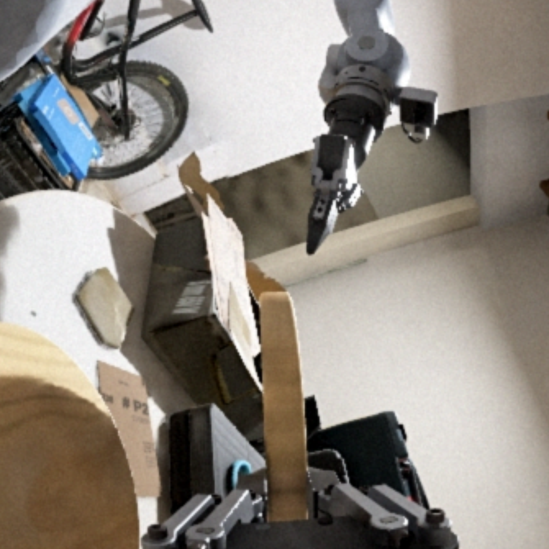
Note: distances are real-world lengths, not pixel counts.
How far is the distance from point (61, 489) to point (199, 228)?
1.453 ft

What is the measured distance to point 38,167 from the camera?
115.6 centimetres

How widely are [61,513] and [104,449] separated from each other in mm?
70

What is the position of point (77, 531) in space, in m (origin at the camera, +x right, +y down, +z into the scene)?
(-0.117, 0.147, 0.209)

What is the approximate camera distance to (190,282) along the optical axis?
526mm

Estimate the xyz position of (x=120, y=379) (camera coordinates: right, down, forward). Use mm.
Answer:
(-150, 99, 401)

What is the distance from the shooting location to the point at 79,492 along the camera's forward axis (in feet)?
0.75

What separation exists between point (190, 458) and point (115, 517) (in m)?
0.18

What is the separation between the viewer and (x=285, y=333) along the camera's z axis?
0.23m

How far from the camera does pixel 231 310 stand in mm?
570

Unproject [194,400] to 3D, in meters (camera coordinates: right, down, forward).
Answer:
(-0.108, 0.168, 0.567)

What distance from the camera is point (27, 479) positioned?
0.627 feet

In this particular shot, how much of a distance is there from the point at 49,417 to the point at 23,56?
0.20m

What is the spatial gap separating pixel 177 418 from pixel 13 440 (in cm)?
28.6

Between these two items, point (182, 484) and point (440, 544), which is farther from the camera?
point (182, 484)

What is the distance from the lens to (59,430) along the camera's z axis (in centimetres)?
23.6

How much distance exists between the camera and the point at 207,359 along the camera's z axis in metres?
0.52

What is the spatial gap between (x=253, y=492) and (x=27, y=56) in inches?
8.68

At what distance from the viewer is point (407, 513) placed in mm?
112
